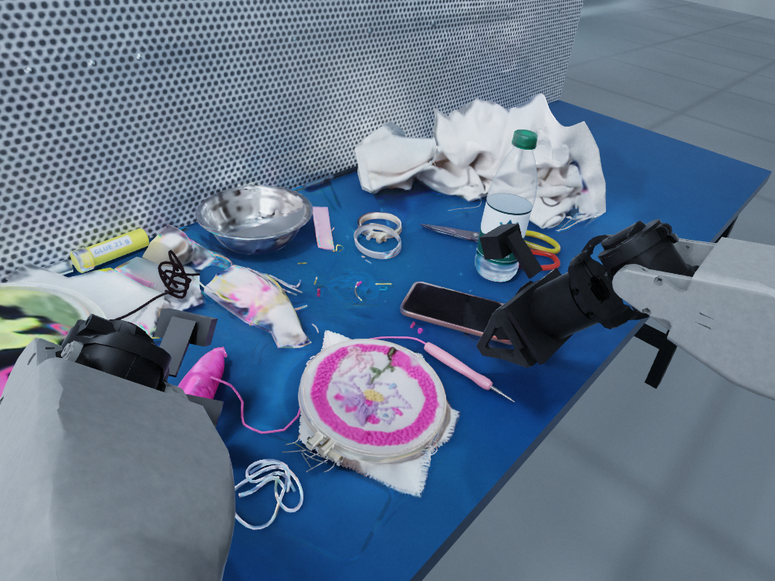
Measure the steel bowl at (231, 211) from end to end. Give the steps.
Physical size ≈ 15.6 cm
Edges: (197, 219), (308, 219)
Apparent size = 308 − 197 = 111 px
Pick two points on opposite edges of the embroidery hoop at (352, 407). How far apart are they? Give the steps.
Physical size ≈ 17.1 cm
Edges: (298, 394), (453, 433)
Apparent size = √((453 − 298)² + (433 − 394)²) = 160 px
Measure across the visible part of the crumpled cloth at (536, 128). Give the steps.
Physical size ≈ 30.4 cm
Edges: (434, 114), (592, 136)
Apparent size = √((592 − 434)² + (136 − 114)²) = 160 px
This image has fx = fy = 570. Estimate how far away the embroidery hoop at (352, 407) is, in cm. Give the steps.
Distance from the camera = focal length × physical size ÷ apparent size = 570 × 17.1 ÷ 160 = 60.9 cm
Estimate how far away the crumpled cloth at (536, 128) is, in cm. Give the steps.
Distance from the camera = focal length × physical size ÷ apparent size = 570 × 30.4 ÷ 160 = 108.3 cm
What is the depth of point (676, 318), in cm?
45.5
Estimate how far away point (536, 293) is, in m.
0.57
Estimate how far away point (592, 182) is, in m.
1.09
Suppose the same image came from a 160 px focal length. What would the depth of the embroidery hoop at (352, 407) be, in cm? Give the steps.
Distance from the camera = focal length × physical size ÷ apparent size = 160 × 17.1 ÷ 160 = 17.1 cm
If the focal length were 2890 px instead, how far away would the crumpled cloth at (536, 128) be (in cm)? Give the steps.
Distance from the camera = focal length × physical size ÷ apparent size = 2890 × 30.4 ÷ 160 = 549.1 cm
